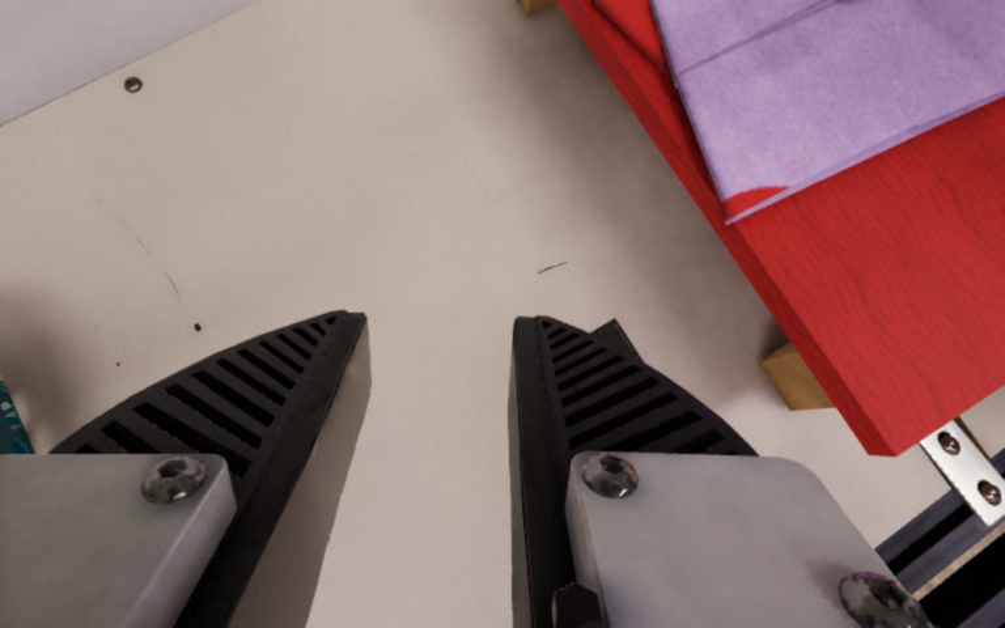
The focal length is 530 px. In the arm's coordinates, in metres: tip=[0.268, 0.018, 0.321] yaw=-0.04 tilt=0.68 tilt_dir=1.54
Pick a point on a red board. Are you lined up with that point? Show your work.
Red board: pixel (899, 370)
Going straight down, the gripper lands at: (472, 404)
Offset right in the picture ≈ 0.223 m
Offset up in the picture ≈ 0.020 m
Picture right, in the arm's axes = (cos(yaw), sin(yaw)) = (cos(-0.04), sin(-0.04)) = (0.999, -0.040)
Picture up, in the arm's axes = (-sin(yaw), cos(yaw)) = (0.040, 0.999)
Move = offset right × picture right + offset up × picture up = 0.223 × (0.999, -0.040) + 0.020 × (0.040, 0.999) = (0.224, 0.011) m
Goal = tip + move = (0.268, 0.018) + (0.224, 0.011) = (0.492, 0.029) m
Distance to move = √(0.224² + 0.011²) = 0.224 m
Lined up (within 0.02 m)? 0.224 ≥ 0.02, so no
